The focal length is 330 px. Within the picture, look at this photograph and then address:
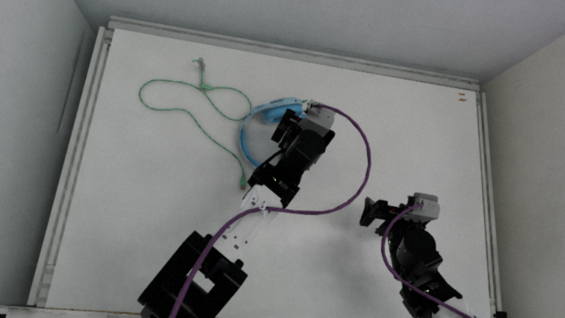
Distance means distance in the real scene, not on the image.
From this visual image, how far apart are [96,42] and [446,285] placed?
103.4 cm

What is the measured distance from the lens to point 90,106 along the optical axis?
2.829ft

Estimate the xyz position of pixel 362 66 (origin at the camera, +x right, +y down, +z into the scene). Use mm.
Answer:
(245, -283, 1028)

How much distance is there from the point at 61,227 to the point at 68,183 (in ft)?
0.34

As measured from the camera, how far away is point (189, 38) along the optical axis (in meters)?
0.95

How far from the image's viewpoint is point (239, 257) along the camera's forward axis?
447mm

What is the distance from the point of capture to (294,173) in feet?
2.04

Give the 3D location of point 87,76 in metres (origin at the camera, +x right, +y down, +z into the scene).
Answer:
(-0.520, -0.219, 0.896)

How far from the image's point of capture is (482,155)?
3.360 ft

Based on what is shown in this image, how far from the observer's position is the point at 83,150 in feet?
2.76

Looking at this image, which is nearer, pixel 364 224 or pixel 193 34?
pixel 364 224

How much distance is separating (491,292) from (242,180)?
0.75 meters

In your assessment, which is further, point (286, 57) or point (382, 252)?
point (286, 57)

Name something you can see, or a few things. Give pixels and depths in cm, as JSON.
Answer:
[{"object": "light blue headphones", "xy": [271, 109], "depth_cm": 84.9}]

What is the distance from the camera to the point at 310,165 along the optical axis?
63.4 centimetres

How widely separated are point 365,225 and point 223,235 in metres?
0.42

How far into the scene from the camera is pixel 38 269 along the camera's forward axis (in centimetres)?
77.0

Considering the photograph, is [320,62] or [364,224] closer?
[364,224]
